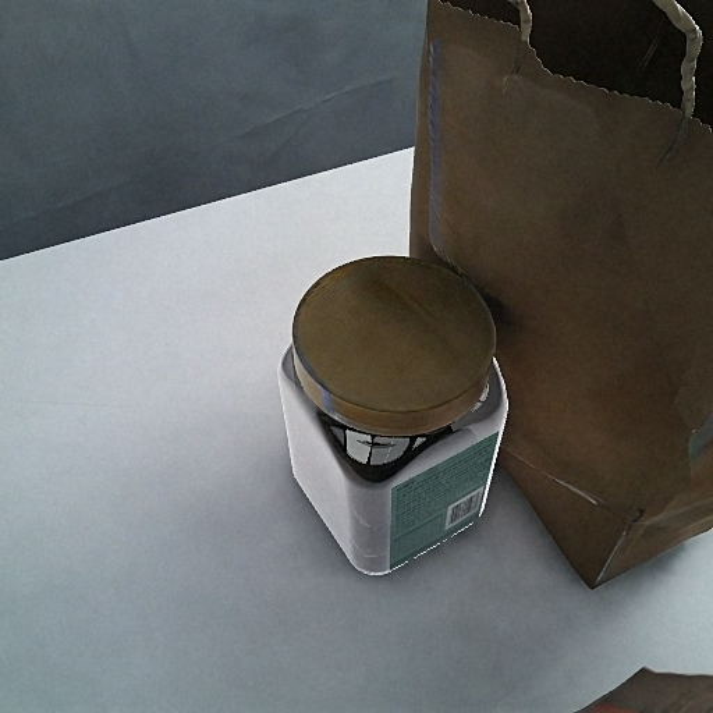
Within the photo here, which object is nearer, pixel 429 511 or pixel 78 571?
pixel 429 511

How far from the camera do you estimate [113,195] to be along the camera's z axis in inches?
32.24

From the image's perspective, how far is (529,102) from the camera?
292mm

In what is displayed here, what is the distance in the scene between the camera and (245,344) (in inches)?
20.99

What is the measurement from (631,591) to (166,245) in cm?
40.3

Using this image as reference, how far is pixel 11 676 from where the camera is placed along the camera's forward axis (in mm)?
401

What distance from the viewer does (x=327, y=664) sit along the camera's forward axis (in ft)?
1.330

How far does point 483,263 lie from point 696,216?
0.099 m

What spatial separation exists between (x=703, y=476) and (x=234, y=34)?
598 millimetres

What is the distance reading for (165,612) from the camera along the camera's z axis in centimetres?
42.2

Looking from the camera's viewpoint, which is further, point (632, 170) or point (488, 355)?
point (488, 355)

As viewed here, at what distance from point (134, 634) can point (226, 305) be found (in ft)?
0.770

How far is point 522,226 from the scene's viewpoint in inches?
12.78

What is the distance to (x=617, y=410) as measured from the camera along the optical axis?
1.150 feet

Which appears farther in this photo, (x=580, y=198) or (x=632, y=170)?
(x=580, y=198)

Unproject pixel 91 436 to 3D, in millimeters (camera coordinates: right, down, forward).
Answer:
(-169, 51, 488)

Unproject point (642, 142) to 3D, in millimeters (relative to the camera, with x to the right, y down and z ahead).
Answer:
(100, -75, 269)
